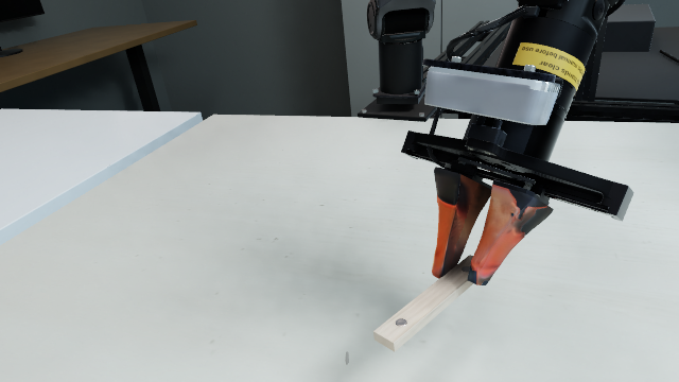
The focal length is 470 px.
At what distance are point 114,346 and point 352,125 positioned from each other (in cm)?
50.9

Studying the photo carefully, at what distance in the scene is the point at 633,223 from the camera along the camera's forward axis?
0.459 m

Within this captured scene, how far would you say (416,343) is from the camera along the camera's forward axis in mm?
351

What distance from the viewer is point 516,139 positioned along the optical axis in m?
0.303

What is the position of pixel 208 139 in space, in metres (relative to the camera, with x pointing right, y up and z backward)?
(-0.222, 0.087, -0.792)

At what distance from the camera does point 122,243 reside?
0.520 metres

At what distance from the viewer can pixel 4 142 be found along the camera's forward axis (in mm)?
865

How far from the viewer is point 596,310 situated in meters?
0.363

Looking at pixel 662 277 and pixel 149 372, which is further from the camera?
pixel 662 277

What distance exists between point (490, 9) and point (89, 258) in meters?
1.939

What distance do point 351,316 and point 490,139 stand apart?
7.15 inches

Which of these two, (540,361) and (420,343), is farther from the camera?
(420,343)

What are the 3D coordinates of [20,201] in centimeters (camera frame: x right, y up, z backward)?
(-42.9, -1.4, -63.1)

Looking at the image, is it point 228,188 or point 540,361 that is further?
point 228,188

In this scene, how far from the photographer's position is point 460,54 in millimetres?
1248

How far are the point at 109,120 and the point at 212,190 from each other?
1.460 ft

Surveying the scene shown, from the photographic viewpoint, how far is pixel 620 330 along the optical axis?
343 millimetres

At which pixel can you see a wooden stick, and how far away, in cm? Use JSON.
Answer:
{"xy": [438, 295], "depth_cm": 32.2}
